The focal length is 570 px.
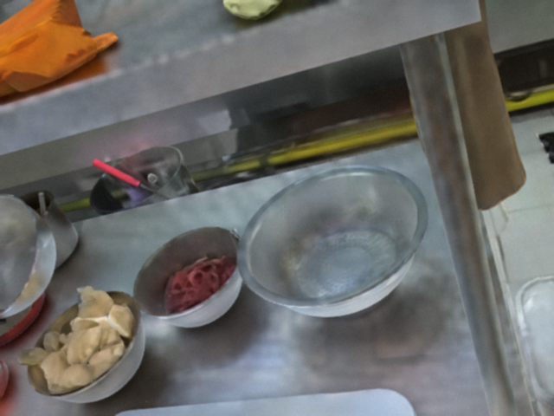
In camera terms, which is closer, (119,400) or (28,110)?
(28,110)

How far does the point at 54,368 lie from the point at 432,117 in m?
0.612

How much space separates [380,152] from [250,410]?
50.8 centimetres

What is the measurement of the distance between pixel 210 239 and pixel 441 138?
577mm

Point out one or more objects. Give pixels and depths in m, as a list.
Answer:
- orange chunk (60,49): 0.343 m

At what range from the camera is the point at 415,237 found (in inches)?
26.11

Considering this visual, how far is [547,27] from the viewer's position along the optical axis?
1925mm

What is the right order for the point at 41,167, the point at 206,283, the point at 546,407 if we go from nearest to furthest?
1. the point at 206,283
2. the point at 546,407
3. the point at 41,167

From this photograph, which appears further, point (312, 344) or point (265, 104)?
point (265, 104)

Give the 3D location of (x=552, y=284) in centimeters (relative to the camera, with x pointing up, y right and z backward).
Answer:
(-16.6, 59.7, -123.9)

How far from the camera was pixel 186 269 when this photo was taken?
0.873 meters

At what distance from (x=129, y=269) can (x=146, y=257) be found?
3.6 centimetres

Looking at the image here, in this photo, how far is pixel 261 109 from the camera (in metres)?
2.269

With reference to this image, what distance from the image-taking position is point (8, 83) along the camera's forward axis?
0.350 m

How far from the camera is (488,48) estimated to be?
60.6 cm

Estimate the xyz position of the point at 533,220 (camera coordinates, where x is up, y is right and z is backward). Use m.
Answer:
(-0.041, 0.837, -1.866)

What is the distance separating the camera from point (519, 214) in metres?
1.907

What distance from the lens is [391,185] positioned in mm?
770
